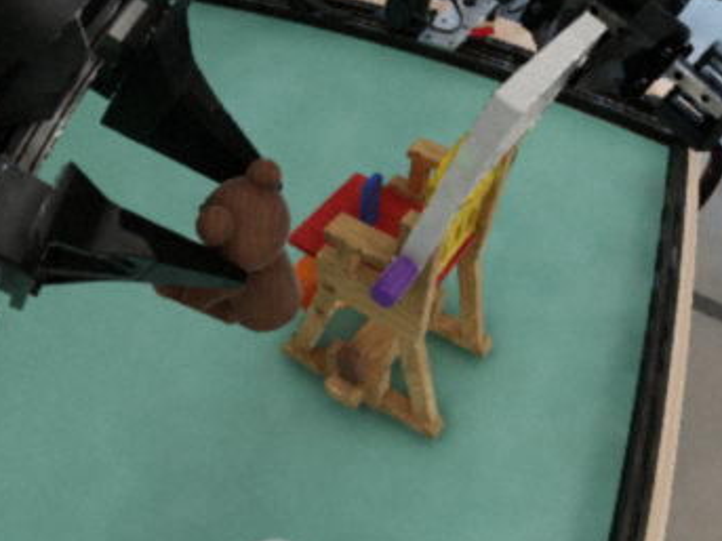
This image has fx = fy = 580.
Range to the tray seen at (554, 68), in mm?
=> 192 mm.
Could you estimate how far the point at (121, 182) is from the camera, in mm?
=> 531 mm.
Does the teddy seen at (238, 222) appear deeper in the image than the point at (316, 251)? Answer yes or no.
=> No.
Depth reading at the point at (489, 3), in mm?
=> 761 mm.
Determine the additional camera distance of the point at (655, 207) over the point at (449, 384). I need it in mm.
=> 134 mm.
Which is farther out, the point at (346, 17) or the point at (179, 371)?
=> The point at (346, 17).
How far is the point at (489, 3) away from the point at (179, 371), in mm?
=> 650 mm.
